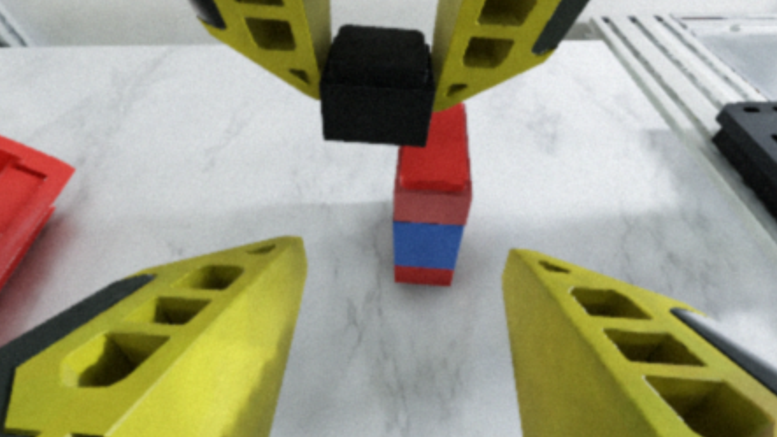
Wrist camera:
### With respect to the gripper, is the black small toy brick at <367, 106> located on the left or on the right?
Left

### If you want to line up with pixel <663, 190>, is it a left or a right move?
Right

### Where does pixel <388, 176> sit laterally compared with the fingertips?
1.5 centimetres left

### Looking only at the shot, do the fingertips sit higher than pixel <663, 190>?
No

